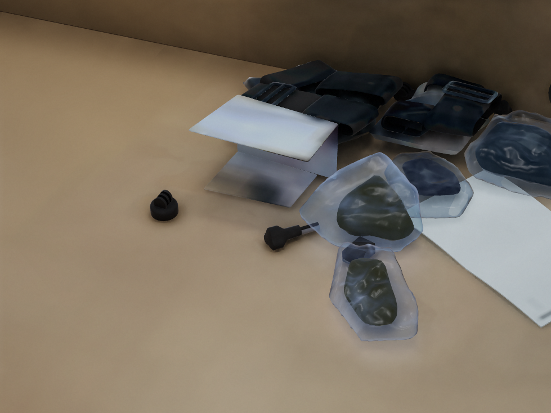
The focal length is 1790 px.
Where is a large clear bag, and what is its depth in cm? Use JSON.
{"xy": [532, 168], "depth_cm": 163.1}
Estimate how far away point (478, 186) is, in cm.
165.5
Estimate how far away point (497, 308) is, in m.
1.525
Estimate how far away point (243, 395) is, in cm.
144.9
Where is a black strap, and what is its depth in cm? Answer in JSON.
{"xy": [429, 111], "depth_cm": 167.8}
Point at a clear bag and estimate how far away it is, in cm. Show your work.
Position in the image: (345, 207)
Edge pixels: (332, 244), (406, 177)
Size in the image = √((406 - 332)² + (244 - 177)²) = 100 px
True size ≈ 9.4 cm
Distance from the camera = focal length × true size / size in the image = 1790 × 9.4 / 100 = 168.3 cm
